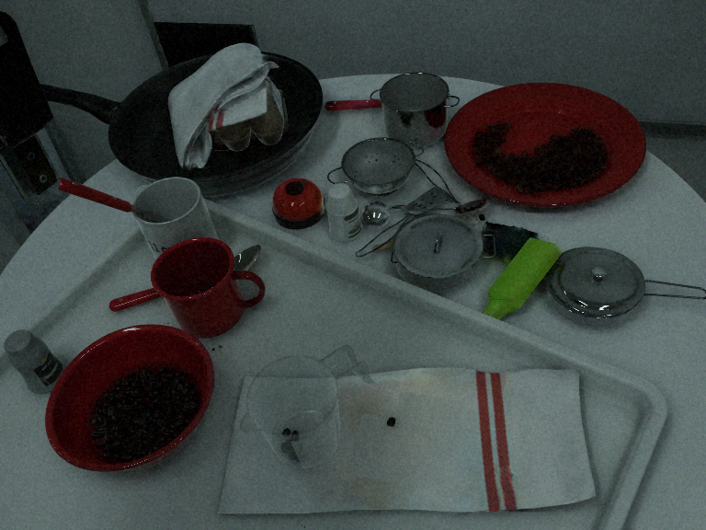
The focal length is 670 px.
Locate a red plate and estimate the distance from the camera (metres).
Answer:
[571, 102], 0.955 metres

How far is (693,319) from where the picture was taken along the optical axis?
71.1cm

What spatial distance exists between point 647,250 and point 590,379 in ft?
0.69

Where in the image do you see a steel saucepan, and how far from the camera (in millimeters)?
(408, 115), 901 millimeters

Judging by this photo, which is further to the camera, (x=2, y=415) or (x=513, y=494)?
(x=2, y=415)

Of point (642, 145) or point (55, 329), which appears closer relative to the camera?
point (55, 329)

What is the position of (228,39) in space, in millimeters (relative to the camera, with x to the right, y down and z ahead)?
(-233, -422, 1259)

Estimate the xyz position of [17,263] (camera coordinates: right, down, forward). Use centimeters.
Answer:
(-43.9, -0.2, 88.2)

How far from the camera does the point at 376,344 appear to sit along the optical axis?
28.65 inches

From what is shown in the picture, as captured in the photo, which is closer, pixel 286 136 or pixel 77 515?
pixel 77 515

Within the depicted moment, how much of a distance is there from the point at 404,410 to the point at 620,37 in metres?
0.75

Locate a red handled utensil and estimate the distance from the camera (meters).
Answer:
[63,187], 0.693 meters

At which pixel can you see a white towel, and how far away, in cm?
(231, 81), 92.5 cm

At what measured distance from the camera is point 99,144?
158.4 centimetres

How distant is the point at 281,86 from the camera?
3.483ft

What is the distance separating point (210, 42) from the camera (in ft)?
4.18

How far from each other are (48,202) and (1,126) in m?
1.57

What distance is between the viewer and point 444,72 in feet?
3.94

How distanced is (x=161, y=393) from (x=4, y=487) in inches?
6.74

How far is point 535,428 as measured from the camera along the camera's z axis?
0.63 meters

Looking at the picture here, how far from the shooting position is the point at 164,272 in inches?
29.39
